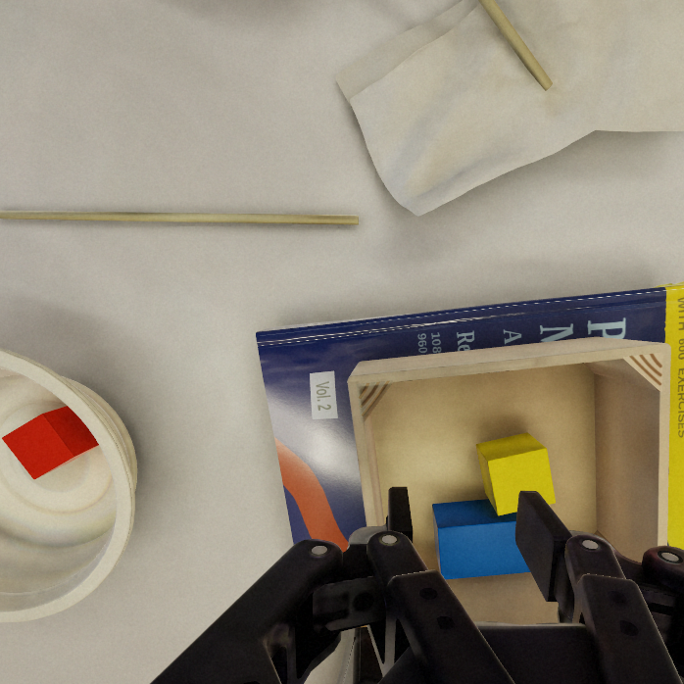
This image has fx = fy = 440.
**How much does the wrist need to advance for the fingertips to be even with the red block located at (52,446)? No need to be exact.**
Looks like 9cm.

**Relative to my fingertips, how far to the side is the yellow block located at (503,463)? No need to be exact.**
Should be 3cm to the right.

**How should I move — left/right, up/down — so the gripper aims at the wooden skewer located at (297,219)? No need to be exact.**
It needs 8cm to the left and 13cm up.

**Which direction along each gripper axis, and how far, to get the fingertips on the spot at (626,400)? No need to be exact.**
Go 9cm to the right, 3cm up and 5cm forward.

**Ignoring left-right and up-down, how far ahead of the fingers along the approach axis is the wooden skewer located at (297,219)? No need to be exact.**
Looks like 12cm.

**need to line up on the spot at (529,369), how much each way
No need to be exact.**
5cm to the right and 4cm up, then it's aligned.

